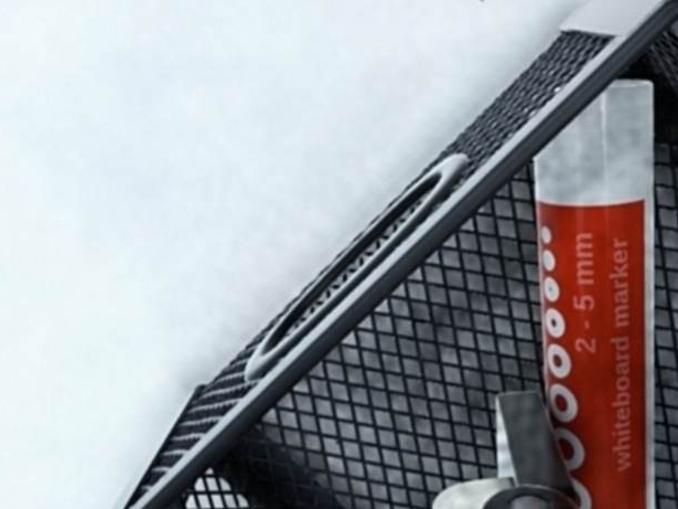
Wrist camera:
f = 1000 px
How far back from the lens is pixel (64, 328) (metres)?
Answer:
Estimated at 0.181 metres.
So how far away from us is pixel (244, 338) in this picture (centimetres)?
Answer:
The depth is 17.9 centimetres.
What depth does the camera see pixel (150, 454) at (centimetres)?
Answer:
Looks like 15.3 centimetres.
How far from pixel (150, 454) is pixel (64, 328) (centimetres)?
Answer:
Looks like 3.9 centimetres.
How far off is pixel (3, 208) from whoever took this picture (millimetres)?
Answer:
176 millimetres from the camera.
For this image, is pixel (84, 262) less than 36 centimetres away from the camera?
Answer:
Yep.
